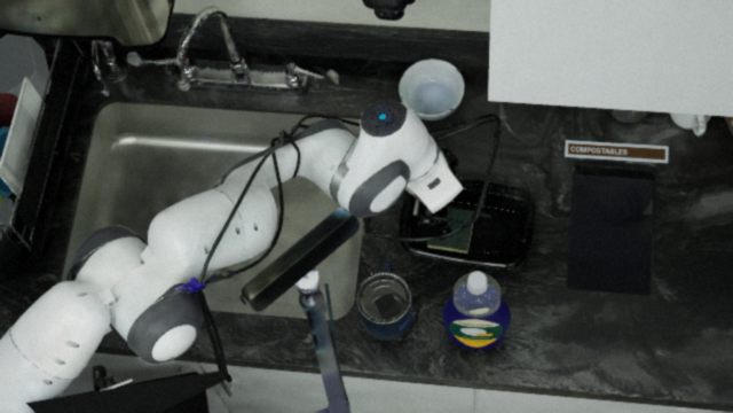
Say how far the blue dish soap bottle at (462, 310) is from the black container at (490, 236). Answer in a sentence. As the crow flies, the blue dish soap bottle at (462, 310) to the black container at (490, 236) is 0.9 ft.
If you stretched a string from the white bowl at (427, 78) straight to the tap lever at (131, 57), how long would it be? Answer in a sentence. Between the white bowl at (427, 78) and the tap lever at (131, 57), the distance is 1.8 ft.
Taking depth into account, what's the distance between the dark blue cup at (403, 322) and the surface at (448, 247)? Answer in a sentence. The vector from the dark blue cup at (403, 322) to the surface at (448, 247) has a length of 0.6 ft.
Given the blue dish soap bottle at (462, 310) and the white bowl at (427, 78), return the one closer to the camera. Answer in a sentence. Depth-wise, of the blue dish soap bottle at (462, 310) and the white bowl at (427, 78), the nearer is the blue dish soap bottle.
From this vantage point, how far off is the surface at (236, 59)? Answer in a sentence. The distance from the camera to the surface at (236, 59) comes out to 7.8 ft.
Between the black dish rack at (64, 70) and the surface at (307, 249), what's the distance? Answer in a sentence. The black dish rack at (64, 70) and the surface at (307, 249) are 3.0 ft apart.
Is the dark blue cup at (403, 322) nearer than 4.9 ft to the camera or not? nope
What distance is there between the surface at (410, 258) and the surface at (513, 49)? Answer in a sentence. The actual distance between the surface at (410, 258) and the surface at (513, 49) is close to 2.1 ft.
